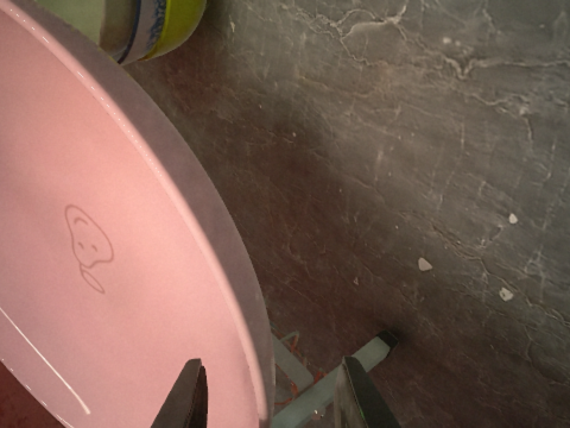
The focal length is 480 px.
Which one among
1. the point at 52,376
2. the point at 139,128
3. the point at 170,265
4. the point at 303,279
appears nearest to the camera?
the point at 139,128

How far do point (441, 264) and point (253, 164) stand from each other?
16.8 cm

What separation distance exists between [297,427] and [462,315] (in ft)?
0.379

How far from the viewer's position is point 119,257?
168mm

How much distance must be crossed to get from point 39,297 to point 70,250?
0.189 feet

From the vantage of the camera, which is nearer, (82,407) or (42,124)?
(42,124)

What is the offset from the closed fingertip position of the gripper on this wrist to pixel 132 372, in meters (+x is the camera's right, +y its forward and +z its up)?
(-0.064, 0.084, -0.027)

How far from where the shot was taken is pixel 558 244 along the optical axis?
0.777 feet

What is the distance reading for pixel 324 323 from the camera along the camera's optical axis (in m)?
0.382

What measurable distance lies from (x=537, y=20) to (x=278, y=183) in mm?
203

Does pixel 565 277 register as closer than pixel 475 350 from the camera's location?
Yes

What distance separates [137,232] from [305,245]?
8.88 inches

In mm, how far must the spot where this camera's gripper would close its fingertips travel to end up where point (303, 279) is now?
260

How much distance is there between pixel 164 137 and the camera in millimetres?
100

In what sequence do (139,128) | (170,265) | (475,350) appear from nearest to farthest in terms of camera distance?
(139,128), (170,265), (475,350)

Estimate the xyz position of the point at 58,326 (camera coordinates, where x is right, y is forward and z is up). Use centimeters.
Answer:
(-11.0, 22.8, -5.5)

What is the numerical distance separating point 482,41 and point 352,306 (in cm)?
19.7

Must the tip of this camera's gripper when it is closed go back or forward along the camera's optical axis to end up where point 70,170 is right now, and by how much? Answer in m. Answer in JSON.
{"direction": "forward", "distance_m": 0.033}

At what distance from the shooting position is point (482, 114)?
24.4 cm

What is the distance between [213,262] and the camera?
0.097 m

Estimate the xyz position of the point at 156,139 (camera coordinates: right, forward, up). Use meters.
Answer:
(-0.026, 0.096, 0.015)

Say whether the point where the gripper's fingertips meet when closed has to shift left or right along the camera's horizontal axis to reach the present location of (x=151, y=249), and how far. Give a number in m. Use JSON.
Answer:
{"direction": "left", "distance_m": 0.040}

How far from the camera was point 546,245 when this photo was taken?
0.241m

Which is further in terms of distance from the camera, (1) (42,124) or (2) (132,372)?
(2) (132,372)

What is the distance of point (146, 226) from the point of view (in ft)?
0.491

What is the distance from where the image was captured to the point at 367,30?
10.84 inches

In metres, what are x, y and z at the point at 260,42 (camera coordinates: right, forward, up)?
(-0.017, 0.339, 0.121)
